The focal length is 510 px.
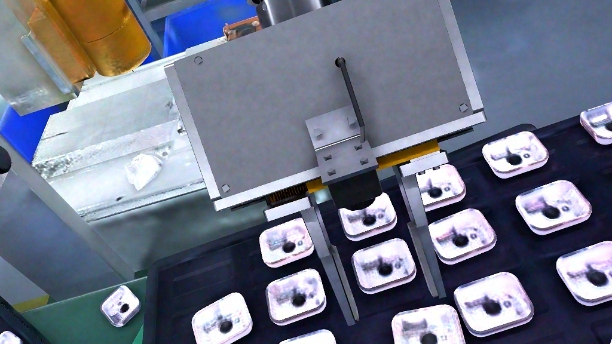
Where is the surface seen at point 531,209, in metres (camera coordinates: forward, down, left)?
(0.371, 0.027, -0.164)

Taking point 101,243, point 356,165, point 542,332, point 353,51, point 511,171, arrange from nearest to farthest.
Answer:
point 356,165
point 353,51
point 542,332
point 511,171
point 101,243

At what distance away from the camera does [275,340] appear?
36.5 cm

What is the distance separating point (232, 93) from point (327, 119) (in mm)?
52

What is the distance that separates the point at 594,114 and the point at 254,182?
29.7 cm

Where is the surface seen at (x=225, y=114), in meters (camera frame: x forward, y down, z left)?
(0.269, -0.030, 0.043)

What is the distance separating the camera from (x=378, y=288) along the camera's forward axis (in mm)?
355

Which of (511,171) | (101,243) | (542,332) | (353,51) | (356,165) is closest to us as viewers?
(356,165)

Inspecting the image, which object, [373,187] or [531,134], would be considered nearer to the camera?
[373,187]

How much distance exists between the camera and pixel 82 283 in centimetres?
70.1

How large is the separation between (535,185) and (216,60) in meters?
0.260

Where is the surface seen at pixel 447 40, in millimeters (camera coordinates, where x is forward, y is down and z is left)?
(259, -67, -72)

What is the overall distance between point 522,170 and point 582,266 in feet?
0.284

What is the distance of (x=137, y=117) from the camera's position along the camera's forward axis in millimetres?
735

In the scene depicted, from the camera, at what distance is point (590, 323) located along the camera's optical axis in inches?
12.12

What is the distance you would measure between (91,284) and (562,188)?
0.605 meters

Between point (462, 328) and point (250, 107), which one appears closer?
point (250, 107)

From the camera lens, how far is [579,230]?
353mm

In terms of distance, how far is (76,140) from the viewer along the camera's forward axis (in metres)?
0.742

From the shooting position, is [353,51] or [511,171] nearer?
[353,51]

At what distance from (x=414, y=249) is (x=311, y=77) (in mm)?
176

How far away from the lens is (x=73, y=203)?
2.274 ft

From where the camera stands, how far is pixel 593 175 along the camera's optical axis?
37.7 centimetres
